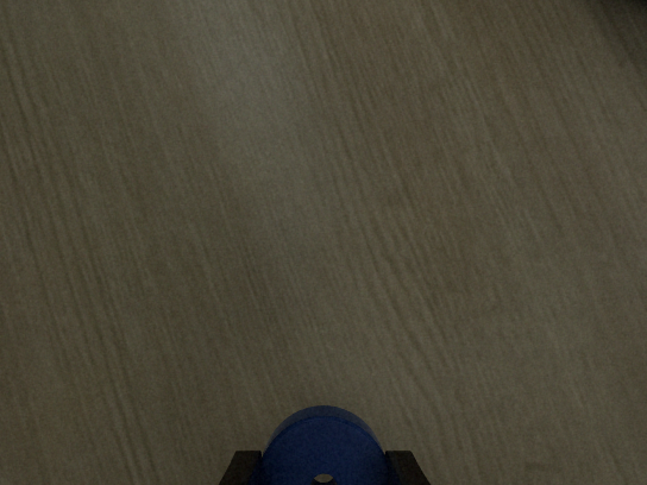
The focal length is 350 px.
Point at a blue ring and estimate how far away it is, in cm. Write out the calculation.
Position in the image: (326, 448)
Endpoints: (258, 483), (387, 483)
Apparent span = 387 - 258 = 129 px
Real span ≈ 3.5 cm
Distance from the camera = focal length * real span / apparent span = 350 * 3.5 / 129 = 9.5 cm
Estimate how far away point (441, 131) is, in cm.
16.8
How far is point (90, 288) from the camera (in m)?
0.157
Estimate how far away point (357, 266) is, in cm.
16.0
